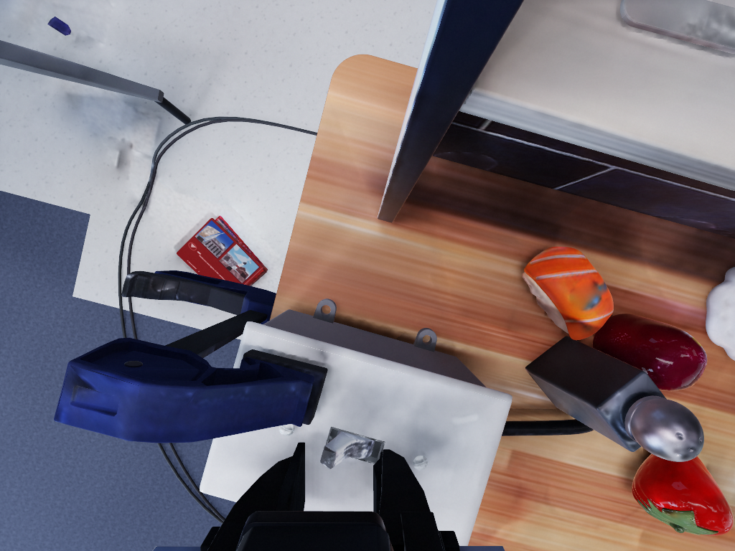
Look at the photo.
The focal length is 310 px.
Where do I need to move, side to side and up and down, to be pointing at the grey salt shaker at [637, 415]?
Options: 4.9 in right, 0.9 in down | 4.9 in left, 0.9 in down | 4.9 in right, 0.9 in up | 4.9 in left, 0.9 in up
4.9 in right, 0.9 in up
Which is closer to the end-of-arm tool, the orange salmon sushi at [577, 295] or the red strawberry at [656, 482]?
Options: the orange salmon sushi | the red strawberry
the orange salmon sushi
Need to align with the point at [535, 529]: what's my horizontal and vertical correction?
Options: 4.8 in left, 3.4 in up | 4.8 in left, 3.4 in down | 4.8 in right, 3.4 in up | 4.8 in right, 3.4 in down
4.8 in right, 3.4 in down
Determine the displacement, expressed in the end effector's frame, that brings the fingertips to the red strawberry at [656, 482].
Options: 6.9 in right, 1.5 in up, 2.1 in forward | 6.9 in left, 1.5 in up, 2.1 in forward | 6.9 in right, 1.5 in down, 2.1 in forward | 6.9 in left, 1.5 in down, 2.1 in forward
6.9 in right, 1.5 in down, 2.1 in forward
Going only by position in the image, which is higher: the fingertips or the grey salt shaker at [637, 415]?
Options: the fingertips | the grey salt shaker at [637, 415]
the grey salt shaker at [637, 415]
